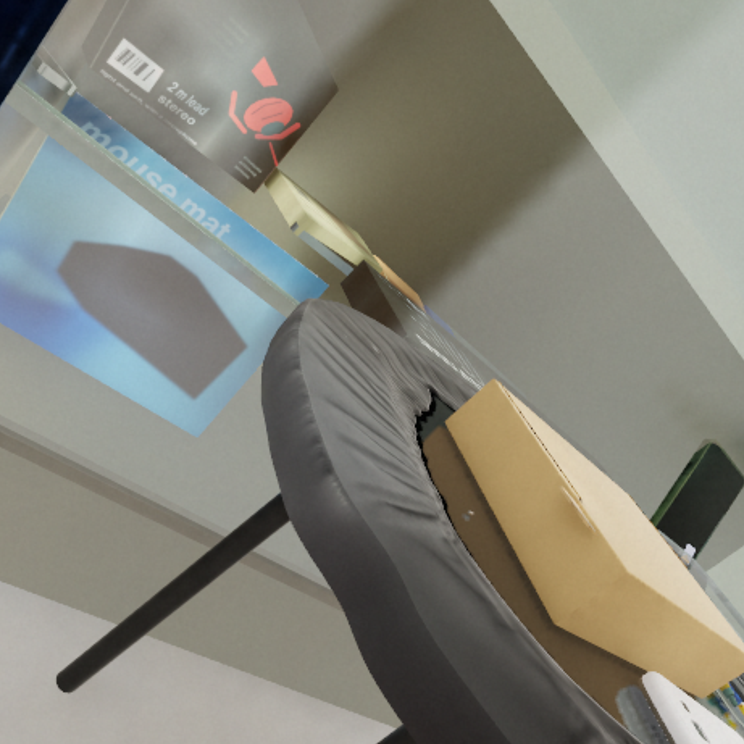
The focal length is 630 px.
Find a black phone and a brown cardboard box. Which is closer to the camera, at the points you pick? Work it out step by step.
Black phone: at (707, 478), depth ~ 67.6 cm
Brown cardboard box: at (617, 609), depth ~ 31.1 cm
Depths: 31.1 < 67.6
Answer: brown cardboard box
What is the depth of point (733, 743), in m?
0.357
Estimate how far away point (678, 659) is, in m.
0.369
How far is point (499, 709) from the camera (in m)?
0.200
